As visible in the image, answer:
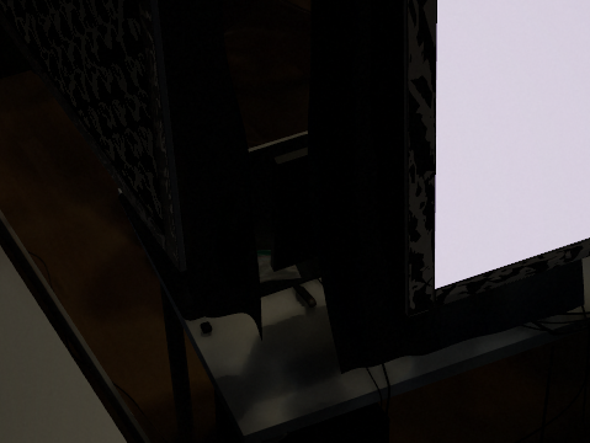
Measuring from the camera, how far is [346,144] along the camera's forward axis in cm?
382.3

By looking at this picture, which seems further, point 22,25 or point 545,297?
point 22,25

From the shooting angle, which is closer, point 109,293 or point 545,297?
point 545,297

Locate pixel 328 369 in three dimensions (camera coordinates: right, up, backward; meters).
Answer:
(0.065, -0.291, -4.210)

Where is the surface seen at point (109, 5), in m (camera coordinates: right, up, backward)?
(-0.334, 0.388, -3.854)

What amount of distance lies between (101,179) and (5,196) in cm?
25.6

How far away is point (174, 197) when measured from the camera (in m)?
3.935

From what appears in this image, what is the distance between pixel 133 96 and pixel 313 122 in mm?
351

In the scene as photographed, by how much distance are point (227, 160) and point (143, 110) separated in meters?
0.178

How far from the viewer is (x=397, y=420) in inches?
199.23

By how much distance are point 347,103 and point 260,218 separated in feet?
2.621

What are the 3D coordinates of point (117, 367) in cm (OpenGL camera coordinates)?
(-43.0, -35.4, -521.3)

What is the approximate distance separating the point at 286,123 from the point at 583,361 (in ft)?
3.005

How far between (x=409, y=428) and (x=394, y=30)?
1.604 m

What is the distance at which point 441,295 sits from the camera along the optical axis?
3965 mm

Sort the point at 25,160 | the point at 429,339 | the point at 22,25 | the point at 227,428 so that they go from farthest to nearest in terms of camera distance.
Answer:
the point at 25,160 → the point at 227,428 → the point at 22,25 → the point at 429,339

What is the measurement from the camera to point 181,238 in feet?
13.166

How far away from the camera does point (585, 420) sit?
503.7 centimetres

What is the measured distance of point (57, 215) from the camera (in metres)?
5.593

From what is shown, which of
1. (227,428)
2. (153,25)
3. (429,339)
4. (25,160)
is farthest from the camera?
(25,160)

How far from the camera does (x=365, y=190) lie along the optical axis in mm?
3922

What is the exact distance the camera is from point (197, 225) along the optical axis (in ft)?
13.197
